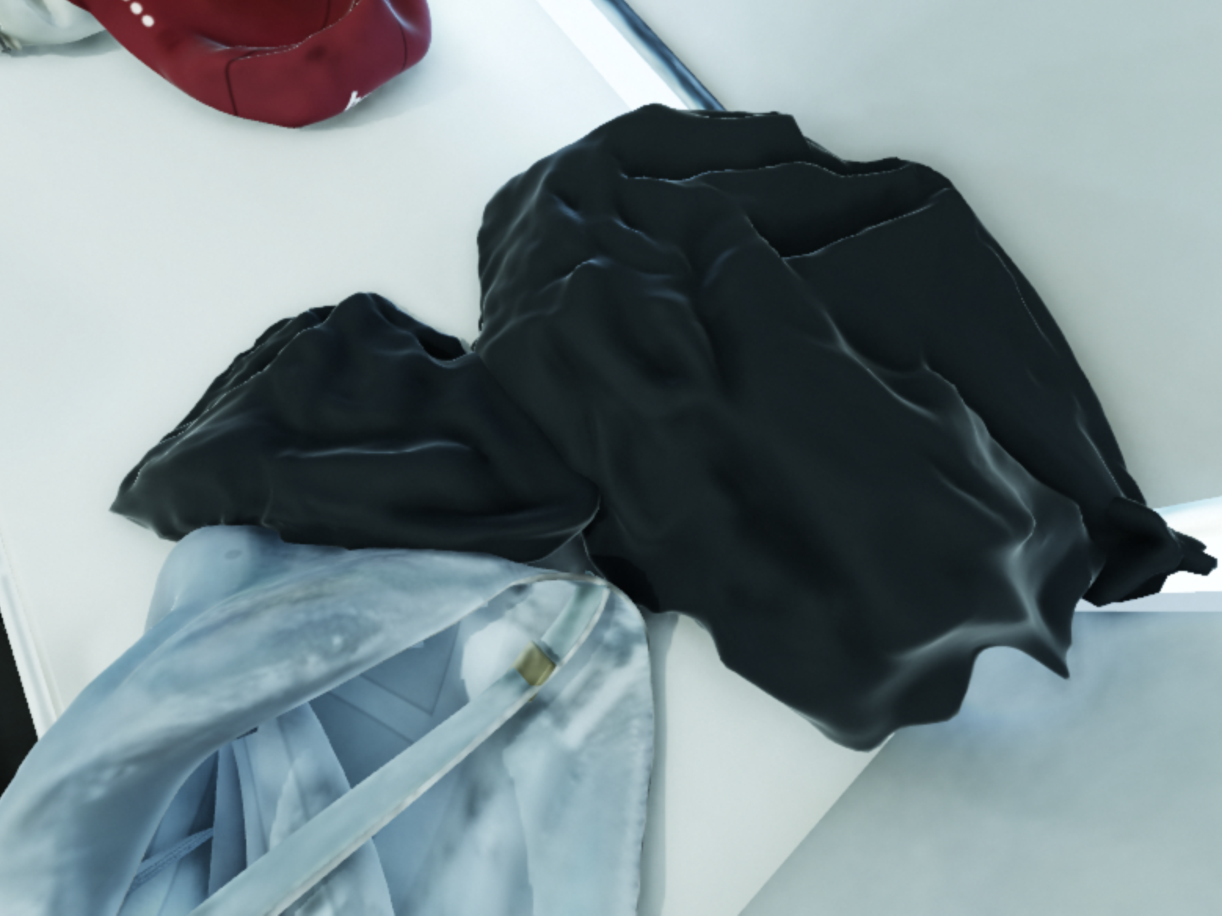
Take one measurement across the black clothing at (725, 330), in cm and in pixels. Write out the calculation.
True size: about 26.3 cm
Edges: (642, 606), (792, 114)
Apparent size = sqrt((792 - 642)^2 + (606 - 114)^2) = 514 px
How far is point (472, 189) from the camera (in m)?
0.33
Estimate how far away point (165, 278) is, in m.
0.27
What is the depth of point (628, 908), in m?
0.18
